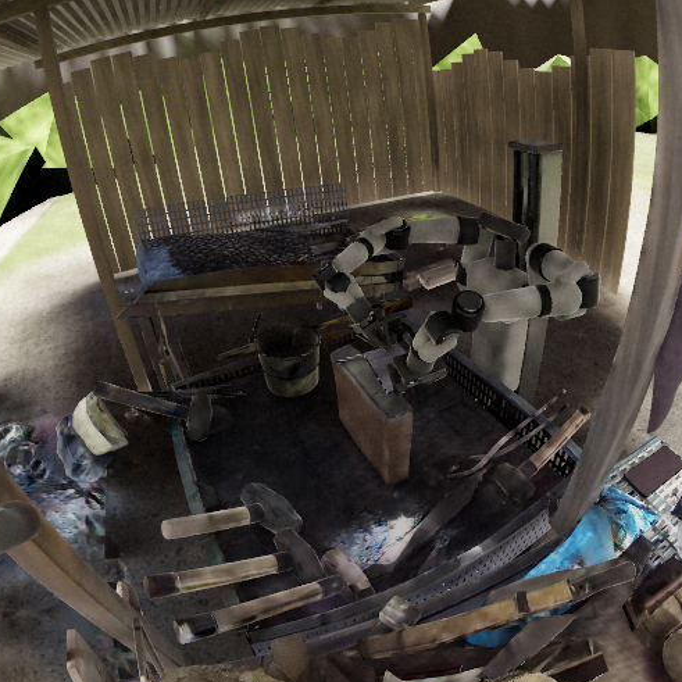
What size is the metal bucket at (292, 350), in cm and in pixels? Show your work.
Physical size ≈ 24.2 cm
Opposite edges: (287, 323), (287, 397)
Apparent size = 397 − 323 = 74 px
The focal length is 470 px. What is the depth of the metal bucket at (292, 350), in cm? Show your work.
Depth = focal length × physical size ÷ apparent size = 470 × 24.2 ÷ 74 = 153.7 cm
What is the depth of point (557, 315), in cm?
82.6
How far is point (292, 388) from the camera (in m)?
1.43
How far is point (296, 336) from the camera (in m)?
1.54
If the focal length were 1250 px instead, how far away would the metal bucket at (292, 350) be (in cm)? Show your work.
Depth = focal length × physical size ÷ apparent size = 1250 × 24.2 ÷ 74 = 408.8 cm
